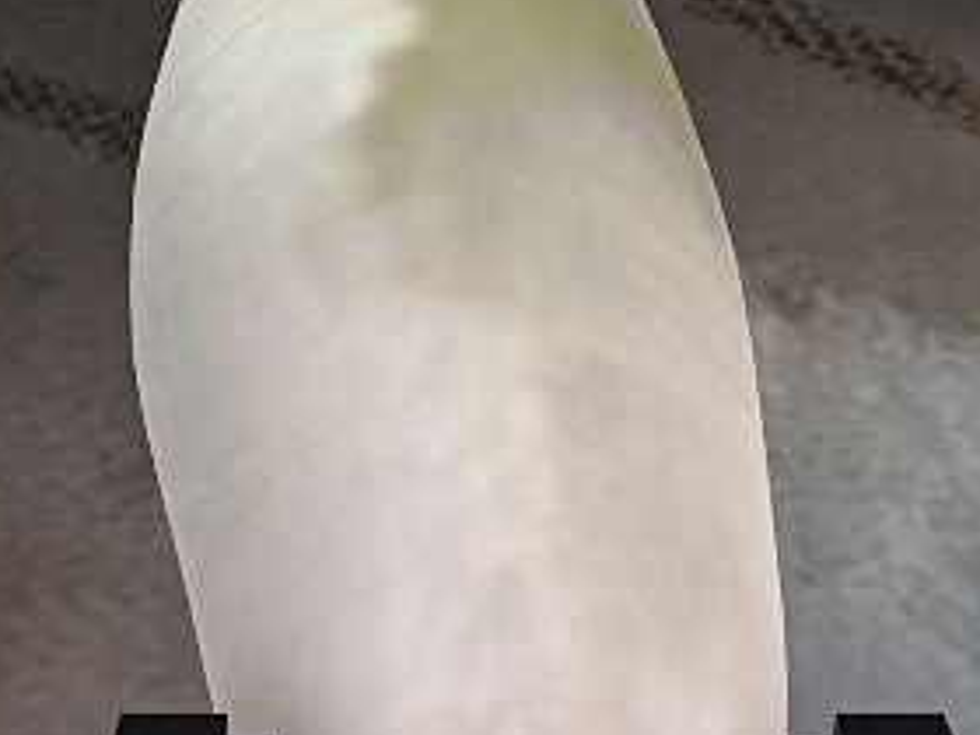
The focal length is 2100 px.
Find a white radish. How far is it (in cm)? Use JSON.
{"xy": [421, 404], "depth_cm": 13.8}
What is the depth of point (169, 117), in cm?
18.1
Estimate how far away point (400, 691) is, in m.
0.125
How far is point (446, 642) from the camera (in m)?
0.126
